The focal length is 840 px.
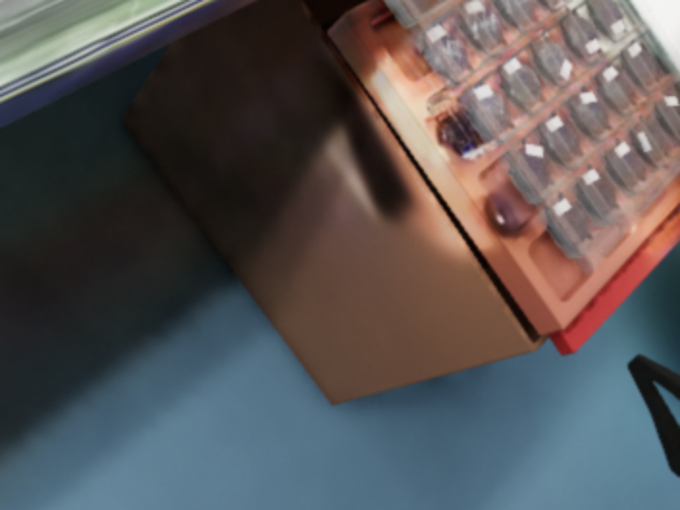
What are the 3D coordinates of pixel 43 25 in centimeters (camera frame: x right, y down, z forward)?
(-11.8, -9.2, 36.9)

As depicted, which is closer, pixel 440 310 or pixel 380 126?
pixel 380 126

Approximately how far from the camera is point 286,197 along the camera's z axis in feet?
3.115

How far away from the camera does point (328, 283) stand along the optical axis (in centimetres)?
98.4

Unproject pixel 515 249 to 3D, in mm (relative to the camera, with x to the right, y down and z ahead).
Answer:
(155, -5, 735)

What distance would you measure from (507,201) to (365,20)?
0.202 m

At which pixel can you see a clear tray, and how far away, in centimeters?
[528,45], 77.8 centimeters

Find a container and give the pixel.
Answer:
(426, 49)

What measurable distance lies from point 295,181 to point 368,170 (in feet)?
0.414

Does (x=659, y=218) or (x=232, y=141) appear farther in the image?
(x=232, y=141)

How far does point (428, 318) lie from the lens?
0.877m

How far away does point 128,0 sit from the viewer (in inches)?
15.32

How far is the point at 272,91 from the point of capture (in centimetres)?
86.2

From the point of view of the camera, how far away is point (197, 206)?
1.113 meters

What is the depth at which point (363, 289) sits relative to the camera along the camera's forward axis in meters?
0.938

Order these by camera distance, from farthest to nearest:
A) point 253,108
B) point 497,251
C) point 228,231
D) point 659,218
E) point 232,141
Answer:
point 228,231 > point 232,141 > point 253,108 > point 659,218 > point 497,251

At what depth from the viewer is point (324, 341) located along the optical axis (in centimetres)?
106.7

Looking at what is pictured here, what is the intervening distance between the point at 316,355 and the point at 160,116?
34.6cm

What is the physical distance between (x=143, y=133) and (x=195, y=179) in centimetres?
9.4
